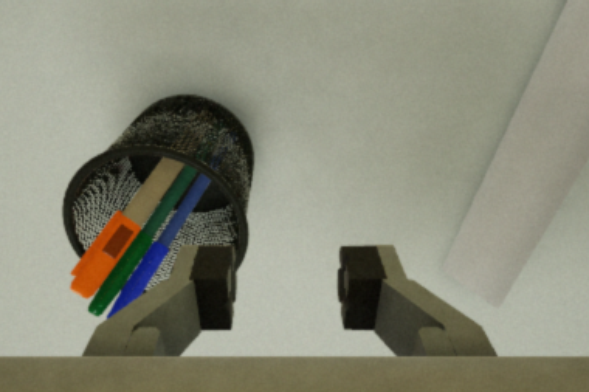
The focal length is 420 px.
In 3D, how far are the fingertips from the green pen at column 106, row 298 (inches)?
4.9
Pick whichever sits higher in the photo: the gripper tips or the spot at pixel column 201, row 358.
the gripper tips
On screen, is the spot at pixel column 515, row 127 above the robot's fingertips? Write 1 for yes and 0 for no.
1
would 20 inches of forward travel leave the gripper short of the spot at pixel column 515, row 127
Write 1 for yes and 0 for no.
0
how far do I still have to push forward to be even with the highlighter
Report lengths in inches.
3.6
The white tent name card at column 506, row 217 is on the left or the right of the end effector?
right
